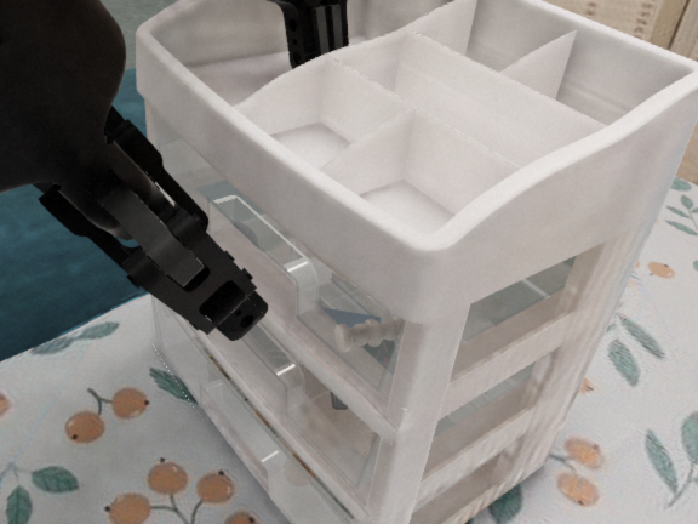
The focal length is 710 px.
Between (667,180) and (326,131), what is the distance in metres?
0.15

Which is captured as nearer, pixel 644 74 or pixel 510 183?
pixel 510 183

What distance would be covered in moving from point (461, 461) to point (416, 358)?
4.21 inches

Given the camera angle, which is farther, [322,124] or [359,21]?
[359,21]

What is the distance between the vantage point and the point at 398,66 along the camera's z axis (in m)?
0.35

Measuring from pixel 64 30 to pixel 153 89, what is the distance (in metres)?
0.16

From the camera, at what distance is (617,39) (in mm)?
306

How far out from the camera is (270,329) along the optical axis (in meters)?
0.32

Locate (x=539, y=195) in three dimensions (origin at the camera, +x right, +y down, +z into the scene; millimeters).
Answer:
(64, -22, 241)

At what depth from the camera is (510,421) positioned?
34.9 cm

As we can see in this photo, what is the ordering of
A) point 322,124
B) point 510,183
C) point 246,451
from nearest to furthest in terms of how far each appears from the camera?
point 510,183 < point 322,124 < point 246,451

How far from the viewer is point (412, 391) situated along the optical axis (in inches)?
10.21

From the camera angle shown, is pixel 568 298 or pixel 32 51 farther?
pixel 568 298

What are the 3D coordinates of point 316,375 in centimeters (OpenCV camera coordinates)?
(-1.4, 4.8, 30.0)

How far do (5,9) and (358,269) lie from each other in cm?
13.3

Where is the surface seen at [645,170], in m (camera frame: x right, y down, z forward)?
(0.116, -0.036, 0.282)

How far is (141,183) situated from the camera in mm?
211

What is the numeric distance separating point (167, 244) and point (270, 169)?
0.260 feet

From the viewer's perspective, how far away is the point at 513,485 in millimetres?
410

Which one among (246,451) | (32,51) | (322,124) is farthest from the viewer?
(246,451)

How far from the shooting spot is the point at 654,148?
277mm

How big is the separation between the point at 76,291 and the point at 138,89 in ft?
0.68

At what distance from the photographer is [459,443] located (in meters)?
0.35
